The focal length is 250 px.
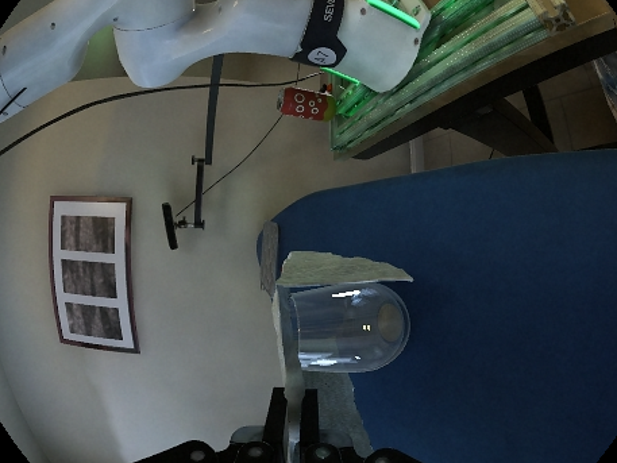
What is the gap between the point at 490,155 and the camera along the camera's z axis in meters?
0.885

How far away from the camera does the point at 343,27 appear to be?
0.730ft

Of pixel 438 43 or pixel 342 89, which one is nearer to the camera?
pixel 438 43

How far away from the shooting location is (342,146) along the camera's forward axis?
1.711 feet

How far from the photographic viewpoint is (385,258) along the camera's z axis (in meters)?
0.260

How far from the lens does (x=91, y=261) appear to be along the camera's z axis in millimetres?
758

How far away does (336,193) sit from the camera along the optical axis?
0.380 meters

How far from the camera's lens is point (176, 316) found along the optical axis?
896mm

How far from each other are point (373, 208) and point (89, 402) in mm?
1494

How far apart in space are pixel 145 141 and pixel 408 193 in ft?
3.363

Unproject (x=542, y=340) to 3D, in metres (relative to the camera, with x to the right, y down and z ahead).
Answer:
(0.141, 0.068, 0.098)

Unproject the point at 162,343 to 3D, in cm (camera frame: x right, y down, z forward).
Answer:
(-60.7, 46.9, 87.1)

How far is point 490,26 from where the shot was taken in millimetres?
156

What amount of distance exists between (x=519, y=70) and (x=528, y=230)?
23.7 centimetres

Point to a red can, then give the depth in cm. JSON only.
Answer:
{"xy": [288, 100], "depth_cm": 45.8}

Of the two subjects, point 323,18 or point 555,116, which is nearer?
point 323,18

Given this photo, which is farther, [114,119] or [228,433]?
[228,433]

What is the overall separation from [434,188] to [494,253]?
0.269 ft
